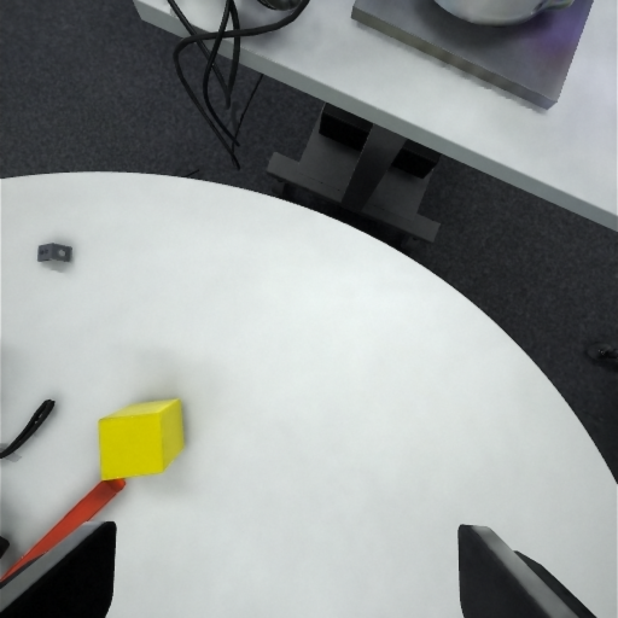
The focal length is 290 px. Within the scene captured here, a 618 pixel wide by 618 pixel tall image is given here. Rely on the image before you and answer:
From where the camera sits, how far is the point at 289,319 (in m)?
0.302

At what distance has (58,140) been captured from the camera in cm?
101.0

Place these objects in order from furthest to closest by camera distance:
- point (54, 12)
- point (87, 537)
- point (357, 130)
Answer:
point (54, 12)
point (357, 130)
point (87, 537)

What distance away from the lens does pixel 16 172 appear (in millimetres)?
996

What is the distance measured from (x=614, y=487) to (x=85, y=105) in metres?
1.618

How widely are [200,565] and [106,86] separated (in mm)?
1429

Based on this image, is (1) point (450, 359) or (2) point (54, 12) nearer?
(1) point (450, 359)

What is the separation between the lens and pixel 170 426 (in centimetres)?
26.0

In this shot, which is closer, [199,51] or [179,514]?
[179,514]

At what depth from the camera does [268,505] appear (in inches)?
11.40

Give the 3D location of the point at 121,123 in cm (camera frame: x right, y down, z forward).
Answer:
(-66.9, -66.0, 102.5)

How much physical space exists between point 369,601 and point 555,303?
47.34 inches

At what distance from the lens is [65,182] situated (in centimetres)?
29.6

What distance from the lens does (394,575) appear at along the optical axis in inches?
11.55

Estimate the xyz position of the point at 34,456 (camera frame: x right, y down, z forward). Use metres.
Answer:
(-0.265, 0.143, 0.278)

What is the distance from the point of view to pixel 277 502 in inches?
11.42

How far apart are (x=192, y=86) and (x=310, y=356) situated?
1215 mm
